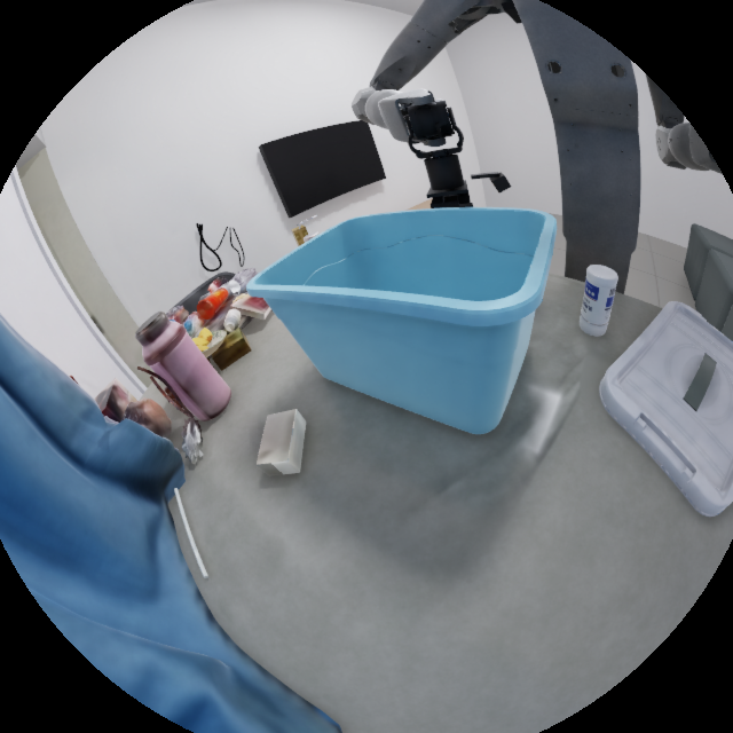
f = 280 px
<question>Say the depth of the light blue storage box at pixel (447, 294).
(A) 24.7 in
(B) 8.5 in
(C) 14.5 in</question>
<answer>(C)</answer>
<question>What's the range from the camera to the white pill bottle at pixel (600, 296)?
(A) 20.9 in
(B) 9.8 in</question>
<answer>(B)</answer>
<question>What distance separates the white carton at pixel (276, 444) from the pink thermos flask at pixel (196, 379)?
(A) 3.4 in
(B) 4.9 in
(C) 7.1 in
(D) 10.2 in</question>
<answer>(C)</answer>
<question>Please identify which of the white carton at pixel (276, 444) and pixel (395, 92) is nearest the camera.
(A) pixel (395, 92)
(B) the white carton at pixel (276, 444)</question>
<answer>(B)</answer>
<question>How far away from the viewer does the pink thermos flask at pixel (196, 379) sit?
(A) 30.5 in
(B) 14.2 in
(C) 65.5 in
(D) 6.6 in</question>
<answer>(B)</answer>
